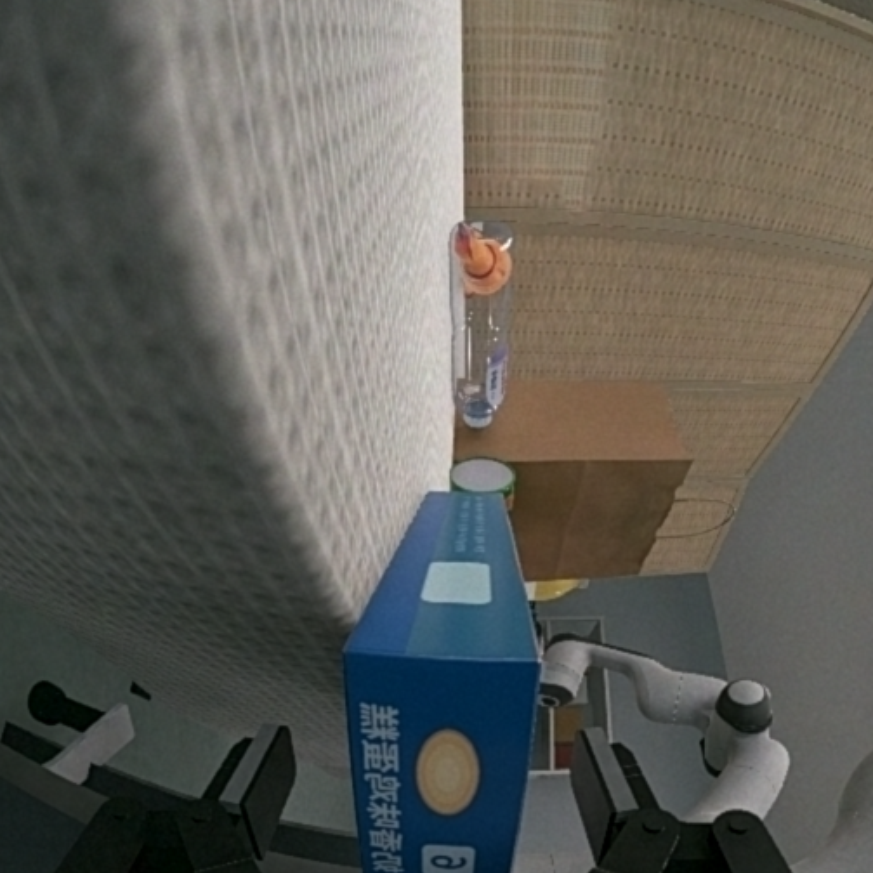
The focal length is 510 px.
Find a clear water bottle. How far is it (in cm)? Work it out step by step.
Position in the image: (474, 396)
Edges: (451, 318), (508, 318)
Span in the image = 508 − 451 = 57 px
True span ≈ 5.2 cm
Depth = focal length × true span / span in the image = 510 × 5.2 / 57 = 46.5 cm
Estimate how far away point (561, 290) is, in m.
1.010
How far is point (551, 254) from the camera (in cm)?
94.0
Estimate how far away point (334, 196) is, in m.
0.090
